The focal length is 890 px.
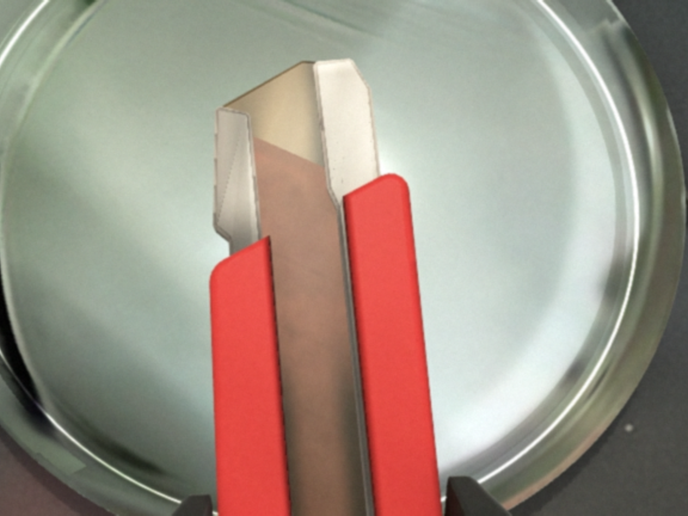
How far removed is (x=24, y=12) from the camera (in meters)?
0.201

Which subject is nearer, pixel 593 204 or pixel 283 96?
pixel 283 96

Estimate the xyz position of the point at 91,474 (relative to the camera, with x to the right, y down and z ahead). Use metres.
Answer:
(-0.051, 0.044, 0.177)

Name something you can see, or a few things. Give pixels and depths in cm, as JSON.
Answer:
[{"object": "red utility knife", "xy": [314, 401], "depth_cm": 11.6}]

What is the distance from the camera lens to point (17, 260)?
18.9cm

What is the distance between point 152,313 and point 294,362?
79 mm

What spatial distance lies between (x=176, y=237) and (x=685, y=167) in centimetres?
11.5

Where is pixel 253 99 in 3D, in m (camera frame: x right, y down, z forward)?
(-0.013, -0.023, 0.126)

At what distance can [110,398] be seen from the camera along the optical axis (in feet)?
0.603

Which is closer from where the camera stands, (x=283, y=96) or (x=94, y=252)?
(x=283, y=96)

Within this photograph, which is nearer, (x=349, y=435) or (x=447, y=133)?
(x=349, y=435)

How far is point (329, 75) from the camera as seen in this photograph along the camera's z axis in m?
0.125

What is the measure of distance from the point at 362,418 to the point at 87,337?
92mm

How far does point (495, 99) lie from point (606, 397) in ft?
0.228

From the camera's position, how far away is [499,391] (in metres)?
0.187

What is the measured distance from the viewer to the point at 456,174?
0.647 feet

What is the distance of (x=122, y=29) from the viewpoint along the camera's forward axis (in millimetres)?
202

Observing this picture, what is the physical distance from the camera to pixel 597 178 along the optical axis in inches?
7.80
